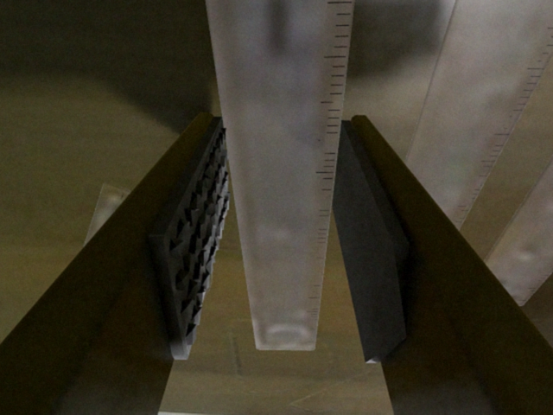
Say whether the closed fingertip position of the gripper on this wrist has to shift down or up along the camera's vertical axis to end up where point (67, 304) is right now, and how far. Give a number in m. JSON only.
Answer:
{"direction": "down", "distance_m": 0.021}

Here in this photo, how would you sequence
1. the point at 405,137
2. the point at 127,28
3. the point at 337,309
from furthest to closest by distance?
the point at 337,309, the point at 405,137, the point at 127,28

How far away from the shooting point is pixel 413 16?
0.293 ft

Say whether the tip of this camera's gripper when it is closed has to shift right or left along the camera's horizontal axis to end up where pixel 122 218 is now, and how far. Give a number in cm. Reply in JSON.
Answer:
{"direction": "left", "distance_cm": 2.1}

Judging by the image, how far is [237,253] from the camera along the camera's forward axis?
0.156m

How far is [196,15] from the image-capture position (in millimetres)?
90

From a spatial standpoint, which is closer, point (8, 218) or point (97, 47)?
point (97, 47)

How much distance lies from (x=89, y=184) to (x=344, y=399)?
0.800ft

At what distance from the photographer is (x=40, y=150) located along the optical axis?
0.396 ft

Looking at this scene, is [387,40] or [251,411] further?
[251,411]

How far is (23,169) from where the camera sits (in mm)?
126

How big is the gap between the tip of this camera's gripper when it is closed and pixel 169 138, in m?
0.044

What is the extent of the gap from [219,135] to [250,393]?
0.247 meters

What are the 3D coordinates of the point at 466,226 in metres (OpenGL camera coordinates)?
(0.074, -0.008, -0.140)

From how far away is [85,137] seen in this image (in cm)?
11.6

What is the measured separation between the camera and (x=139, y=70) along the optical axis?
0.330ft

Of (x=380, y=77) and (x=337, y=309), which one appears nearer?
(x=380, y=77)

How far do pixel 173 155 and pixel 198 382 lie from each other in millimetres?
241

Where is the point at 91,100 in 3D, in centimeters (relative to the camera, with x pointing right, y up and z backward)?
(-5.6, 3.2, -10.8)

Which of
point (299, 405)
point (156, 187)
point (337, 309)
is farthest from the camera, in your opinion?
point (299, 405)

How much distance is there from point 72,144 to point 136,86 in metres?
0.034

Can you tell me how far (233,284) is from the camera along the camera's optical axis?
17.2cm

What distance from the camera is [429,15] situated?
0.292ft

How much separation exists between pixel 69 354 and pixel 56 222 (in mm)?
137

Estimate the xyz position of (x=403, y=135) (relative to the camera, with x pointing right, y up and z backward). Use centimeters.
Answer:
(4.0, 2.3, -11.3)

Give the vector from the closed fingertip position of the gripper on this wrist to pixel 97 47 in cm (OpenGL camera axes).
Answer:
(-5.0, 3.2, -0.4)

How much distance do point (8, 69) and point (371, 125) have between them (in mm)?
103
